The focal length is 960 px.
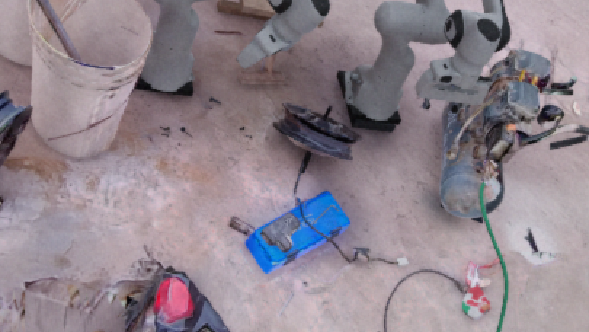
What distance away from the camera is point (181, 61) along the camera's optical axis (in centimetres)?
271.2

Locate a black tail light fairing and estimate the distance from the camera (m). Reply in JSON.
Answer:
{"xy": [176, 316], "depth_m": 2.332}

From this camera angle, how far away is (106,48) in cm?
255.6

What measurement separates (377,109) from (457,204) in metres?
0.404

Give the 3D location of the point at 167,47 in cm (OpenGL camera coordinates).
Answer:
(-34.7, 32.5, -266.6)

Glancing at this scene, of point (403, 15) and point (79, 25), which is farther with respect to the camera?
point (403, 15)

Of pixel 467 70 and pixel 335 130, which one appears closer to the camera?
pixel 467 70

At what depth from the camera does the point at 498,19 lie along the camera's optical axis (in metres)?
2.559

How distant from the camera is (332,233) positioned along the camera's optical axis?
2632 mm

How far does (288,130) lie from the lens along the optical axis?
269.6 cm

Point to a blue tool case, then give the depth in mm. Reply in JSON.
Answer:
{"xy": [261, 248], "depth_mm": 2509}

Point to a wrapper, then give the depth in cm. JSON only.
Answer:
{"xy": [474, 297], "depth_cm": 275.2}

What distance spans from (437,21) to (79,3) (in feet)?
3.329

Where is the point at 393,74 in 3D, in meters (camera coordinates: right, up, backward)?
(0.298, 0.274, -2.899)

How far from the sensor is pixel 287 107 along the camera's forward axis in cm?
279.4

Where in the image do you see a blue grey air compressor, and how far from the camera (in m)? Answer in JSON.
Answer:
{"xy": [515, 105], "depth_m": 2.702}

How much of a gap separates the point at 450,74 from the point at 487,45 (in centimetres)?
12.8

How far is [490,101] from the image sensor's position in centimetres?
277.5

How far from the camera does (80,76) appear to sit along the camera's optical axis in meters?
2.256

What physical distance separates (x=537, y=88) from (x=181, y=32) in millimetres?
1020

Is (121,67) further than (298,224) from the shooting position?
No
